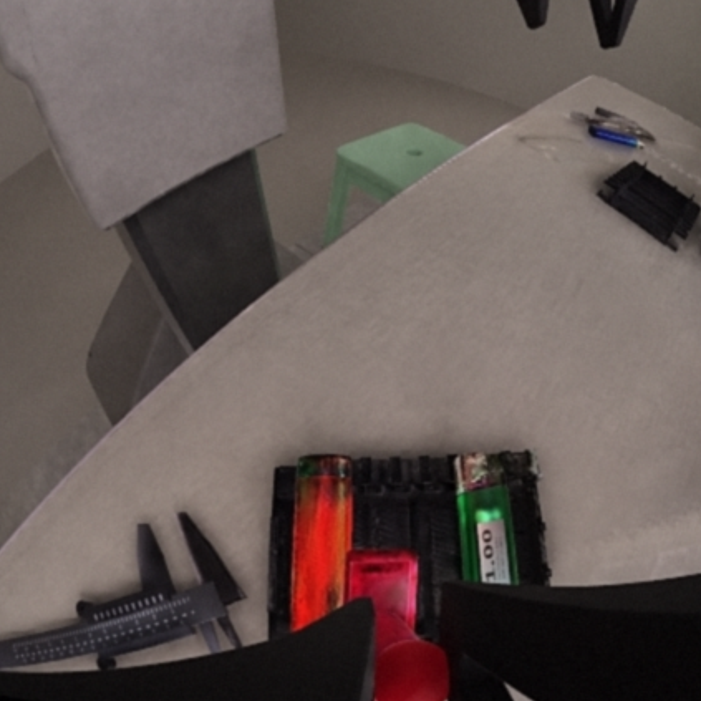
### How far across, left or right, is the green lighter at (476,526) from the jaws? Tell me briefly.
Roughly 3.4cm to the right for the green lighter at (476,526).

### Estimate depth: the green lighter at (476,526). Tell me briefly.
Roughly 13.0cm from the viewpoint.

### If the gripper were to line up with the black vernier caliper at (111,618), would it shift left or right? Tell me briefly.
Should be left.

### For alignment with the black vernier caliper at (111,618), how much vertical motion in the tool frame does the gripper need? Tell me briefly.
Should be 6.4cm down.

